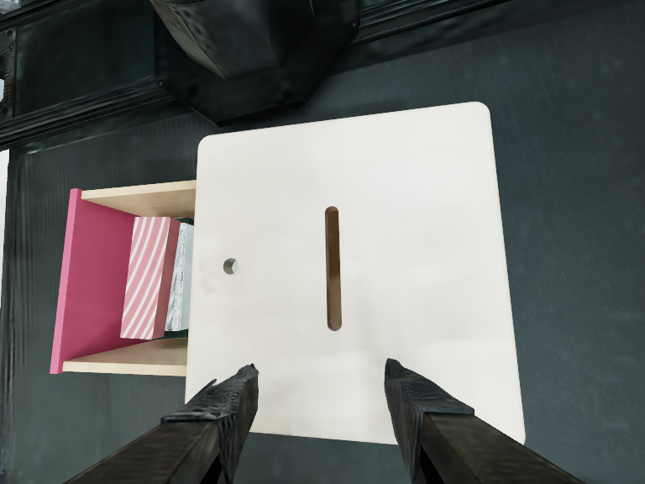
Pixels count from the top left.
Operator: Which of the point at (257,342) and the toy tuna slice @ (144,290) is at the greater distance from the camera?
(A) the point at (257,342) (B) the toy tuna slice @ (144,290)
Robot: B
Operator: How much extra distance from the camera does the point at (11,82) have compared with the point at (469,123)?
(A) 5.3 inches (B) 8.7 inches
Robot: B
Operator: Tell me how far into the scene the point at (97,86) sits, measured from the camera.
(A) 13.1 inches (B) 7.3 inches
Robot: A
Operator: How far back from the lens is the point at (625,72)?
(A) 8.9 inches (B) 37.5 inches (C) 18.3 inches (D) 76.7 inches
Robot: A
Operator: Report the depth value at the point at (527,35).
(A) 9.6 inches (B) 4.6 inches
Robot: A
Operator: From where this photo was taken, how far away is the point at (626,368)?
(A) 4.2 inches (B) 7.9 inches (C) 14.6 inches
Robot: B
